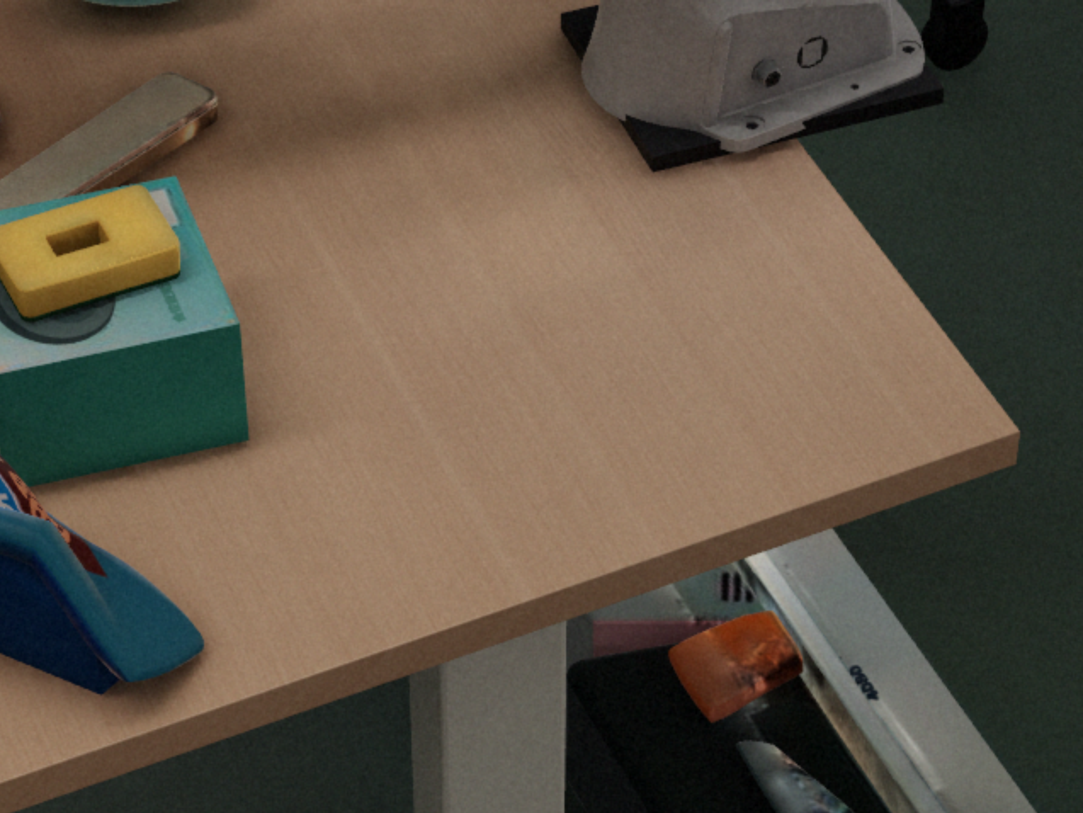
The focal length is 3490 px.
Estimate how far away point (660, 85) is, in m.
2.25
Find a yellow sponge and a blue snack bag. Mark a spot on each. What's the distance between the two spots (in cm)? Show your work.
Yellow sponge: at (119, 240), depth ≈ 205.0 cm
Blue snack bag: at (12, 570), depth ≈ 193.1 cm
Gap across the image ≈ 20.9 cm
Depth gap = 205.0 − 193.1 = 11.9 cm
Straight-line distance = √(gap across the image² + depth gap²) = √(20.9² + 11.9²) = 24.1 cm
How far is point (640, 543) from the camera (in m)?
2.02
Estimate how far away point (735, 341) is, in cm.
213.6
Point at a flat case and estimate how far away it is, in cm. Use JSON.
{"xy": [77, 167], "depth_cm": 225.6}
